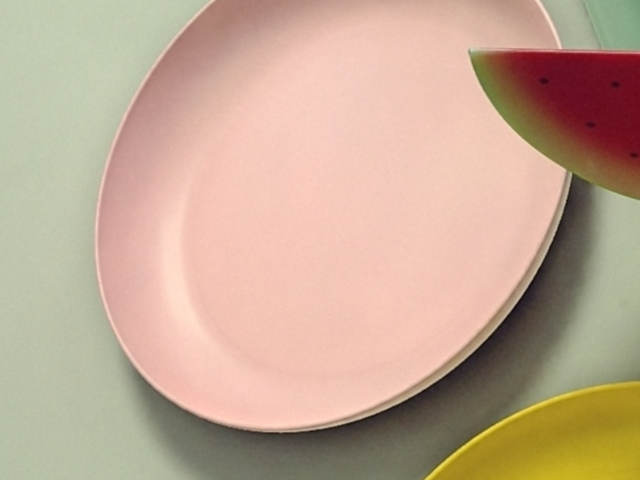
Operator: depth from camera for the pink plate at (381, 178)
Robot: Around 848 mm.
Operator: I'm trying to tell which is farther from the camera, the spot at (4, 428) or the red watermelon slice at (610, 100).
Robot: The spot at (4, 428).
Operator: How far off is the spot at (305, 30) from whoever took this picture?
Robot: Around 891 mm.
